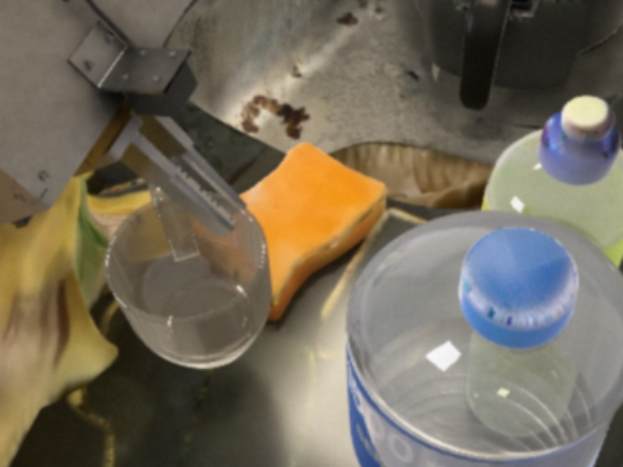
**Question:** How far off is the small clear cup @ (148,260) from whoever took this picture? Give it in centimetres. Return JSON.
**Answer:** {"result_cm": 52.8}

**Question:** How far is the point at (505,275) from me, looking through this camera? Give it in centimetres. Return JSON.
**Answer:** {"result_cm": 23.4}

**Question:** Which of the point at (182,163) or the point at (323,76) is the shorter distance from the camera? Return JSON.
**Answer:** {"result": "point at (182,163)"}

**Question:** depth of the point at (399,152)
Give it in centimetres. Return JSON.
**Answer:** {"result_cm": 85.4}

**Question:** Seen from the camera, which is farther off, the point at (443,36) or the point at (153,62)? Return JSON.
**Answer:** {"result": "point at (443,36)"}

